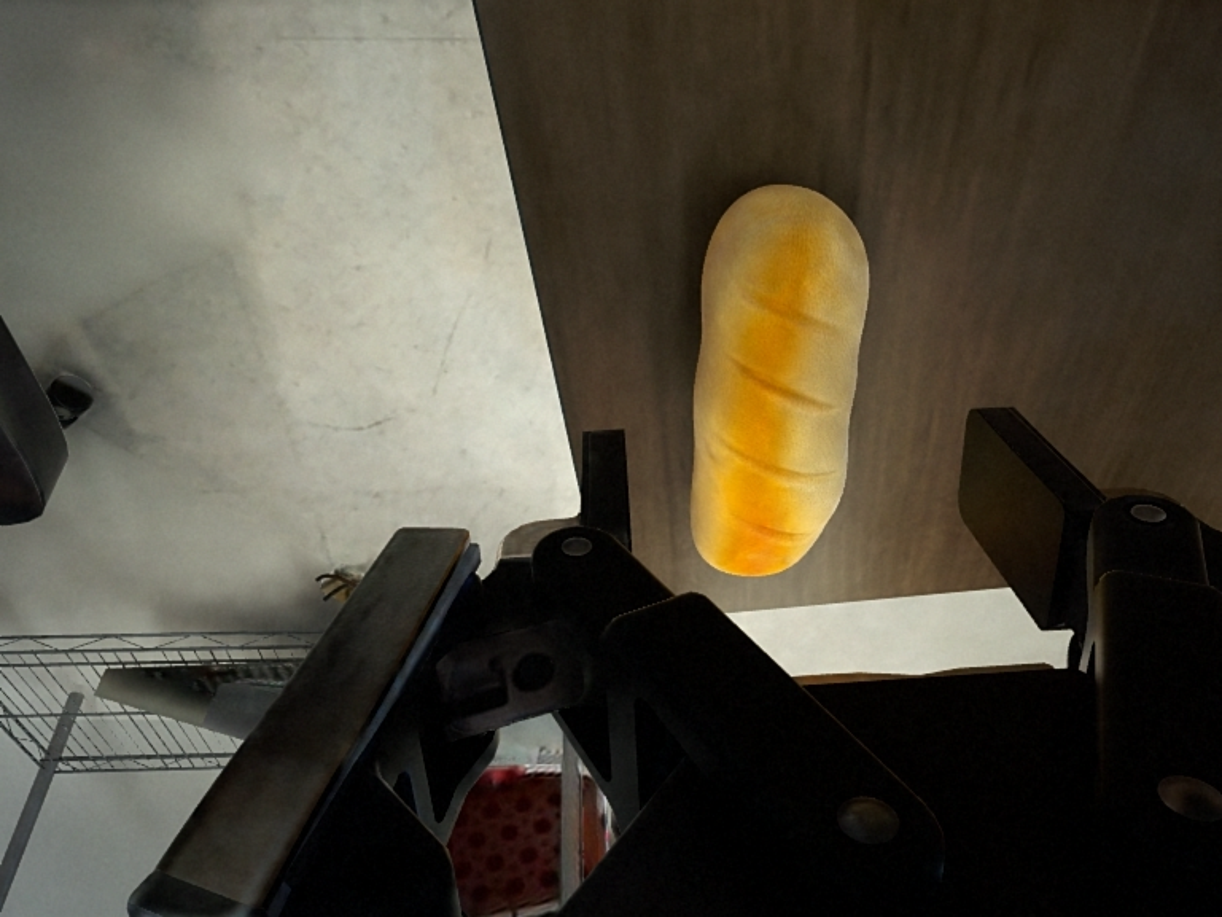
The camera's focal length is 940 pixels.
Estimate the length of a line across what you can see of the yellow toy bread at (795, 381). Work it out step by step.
Real size ≈ 3.1 cm
Opposite edges: (695, 375), (855, 386)
Size in the image = √((855 - 695)² + (386 - 375)²) = 160 px
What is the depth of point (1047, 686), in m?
0.10
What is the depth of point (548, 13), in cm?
14.5
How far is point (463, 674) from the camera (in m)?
0.12
